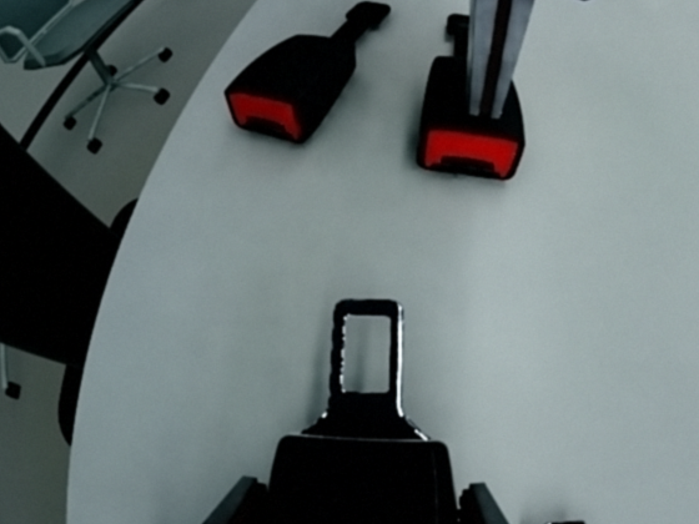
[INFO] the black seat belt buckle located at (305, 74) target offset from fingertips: left 3.6 cm, up 16.7 cm, forward 8.3 cm
